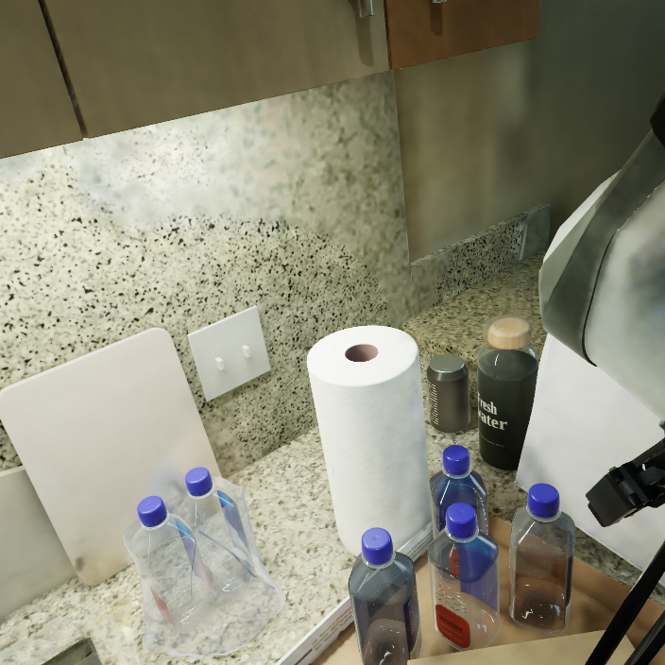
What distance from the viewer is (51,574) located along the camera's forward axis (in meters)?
0.783

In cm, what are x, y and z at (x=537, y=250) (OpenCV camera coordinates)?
(45.2, -18.0, 128.9)

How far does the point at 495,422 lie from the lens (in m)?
0.835

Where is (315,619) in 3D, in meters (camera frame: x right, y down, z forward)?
(-0.021, 0.344, 0.697)

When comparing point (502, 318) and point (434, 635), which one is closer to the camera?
point (434, 635)

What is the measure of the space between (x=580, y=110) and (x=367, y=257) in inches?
25.64

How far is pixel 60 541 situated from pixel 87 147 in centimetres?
51.3

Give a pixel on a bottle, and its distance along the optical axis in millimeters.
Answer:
[536,578], 603 millimeters

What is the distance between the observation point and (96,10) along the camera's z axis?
1.188 ft

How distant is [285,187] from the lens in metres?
0.850

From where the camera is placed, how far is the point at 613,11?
123.2 cm

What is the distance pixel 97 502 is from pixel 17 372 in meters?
0.202

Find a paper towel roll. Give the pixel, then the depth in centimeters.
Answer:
(372, 403), 63.6 centimeters

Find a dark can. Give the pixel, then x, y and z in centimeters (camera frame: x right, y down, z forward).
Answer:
[447,391], at (18.1, 9.3, 91.9)

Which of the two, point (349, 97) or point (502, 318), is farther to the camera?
point (349, 97)

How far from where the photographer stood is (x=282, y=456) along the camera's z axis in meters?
0.974

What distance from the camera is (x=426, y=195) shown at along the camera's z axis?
105.8 centimetres

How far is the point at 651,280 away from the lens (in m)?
0.217

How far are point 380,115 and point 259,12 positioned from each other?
51.9 cm

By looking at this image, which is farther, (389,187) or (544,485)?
(389,187)
